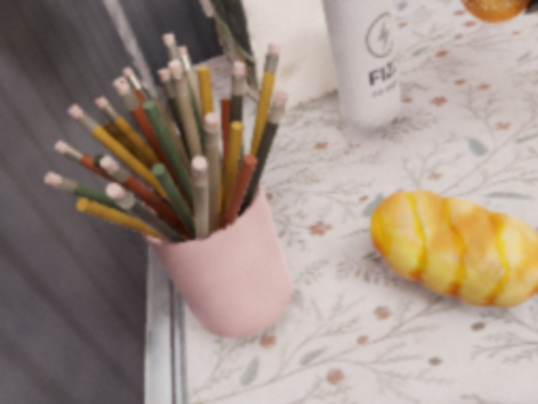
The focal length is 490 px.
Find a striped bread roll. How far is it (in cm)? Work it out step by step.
Pixel: (471, 237)
Opposite edges: (443, 295), (474, 202)
Size in pixels = √((474 − 443)² + (295 − 202)²) = 98 px
Physical size ≈ 6.1 cm
Distance from the camera = focal length × physical size / size in pixels = 490 × 6.1 / 98 = 30.5 cm
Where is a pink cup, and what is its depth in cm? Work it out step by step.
Pixel: (237, 292)
Opposite edges: (178, 293), (281, 246)
Size in pixels = √((281 − 178)² + (293 − 246)²) = 113 px
Physical size ≈ 7.7 cm
Distance from the camera = focal length × physical size / size in pixels = 490 × 7.7 / 113 = 33.4 cm
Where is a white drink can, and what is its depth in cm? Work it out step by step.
Pixel: (362, 28)
Opposite edges: (329, 44), (395, 38)
Size in pixels = √((395 − 329)² + (44 − 38)²) = 66 px
Physical size ≈ 5.7 cm
Distance from the camera = focal length × physical size / size in pixels = 490 × 5.7 / 66 = 42.3 cm
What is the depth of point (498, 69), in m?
0.504
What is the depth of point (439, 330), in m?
0.311
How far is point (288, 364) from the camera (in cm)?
32.5
